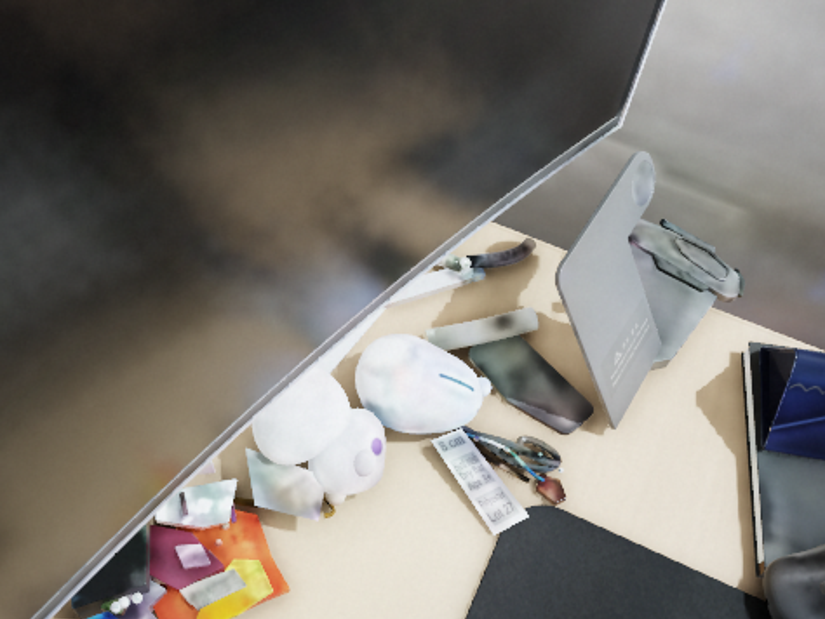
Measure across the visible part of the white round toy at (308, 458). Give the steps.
Actual span ≈ 7.7 cm
Opposite edges: (260, 507), (359, 408)
Span in pixels = √((359 − 260)² + (507 − 408)²) = 140 px
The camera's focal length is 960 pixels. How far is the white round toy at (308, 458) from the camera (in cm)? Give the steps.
Distance from the camera = focal length × actual span / span in pixels = 960 × 7.7 / 140 = 52.8 cm
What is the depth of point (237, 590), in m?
0.512
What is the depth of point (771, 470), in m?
0.557
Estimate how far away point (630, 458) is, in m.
0.574
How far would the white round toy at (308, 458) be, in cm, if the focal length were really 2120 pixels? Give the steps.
Distance from the camera = focal length × actual span / span in pixels = 2120 × 7.7 / 140 = 116.6 cm
